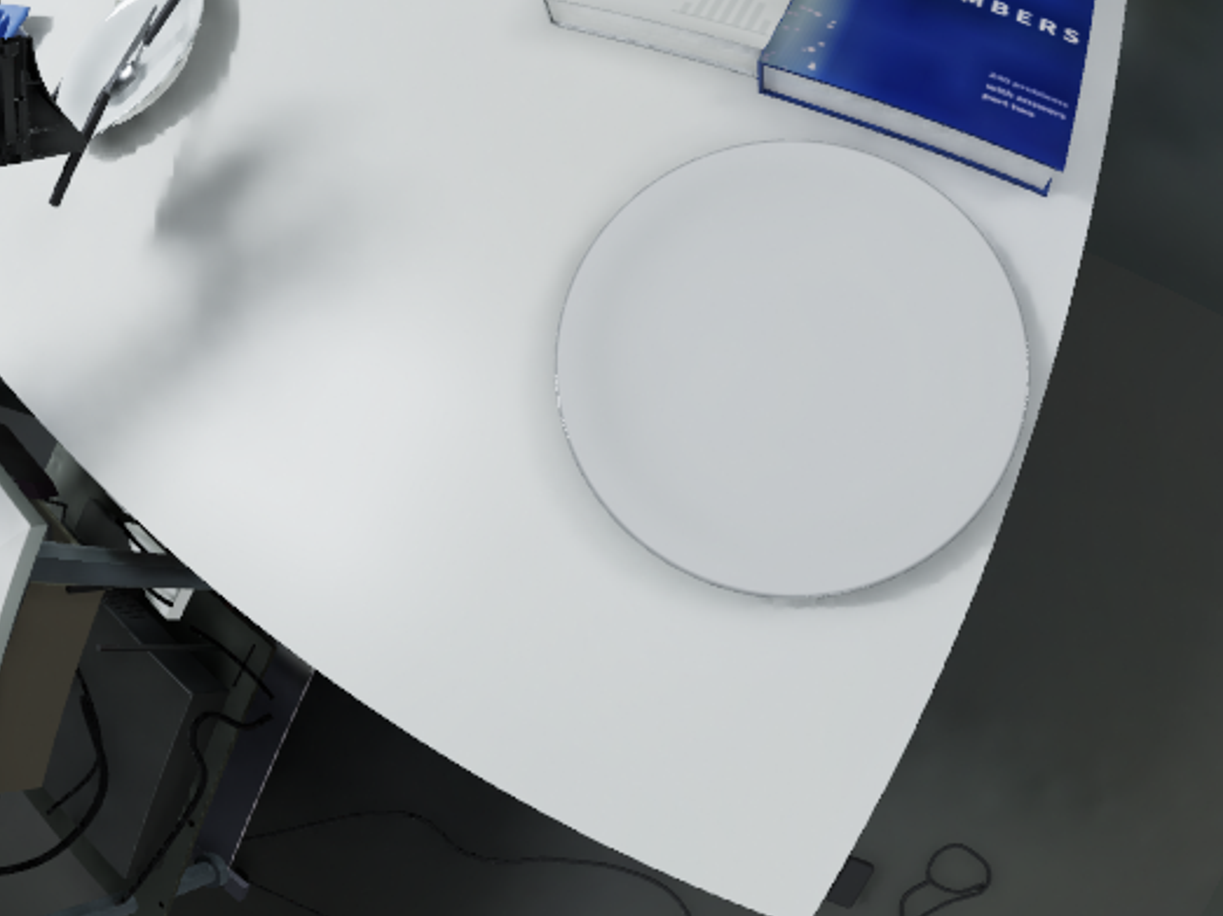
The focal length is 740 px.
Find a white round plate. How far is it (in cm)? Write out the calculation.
Pixel: (825, 392)
Edges: (553, 370), (1030, 370)
Apparent size = 1030 - 553 = 477 px
True size ≈ 28.4 cm
Depth = focal length · true size / apparent size = 740 · 28.4 / 477 = 44.1 cm
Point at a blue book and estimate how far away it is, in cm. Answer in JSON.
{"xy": [879, 43], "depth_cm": 46.7}
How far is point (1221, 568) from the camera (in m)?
1.002
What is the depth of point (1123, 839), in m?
0.889
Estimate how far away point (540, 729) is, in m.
0.397
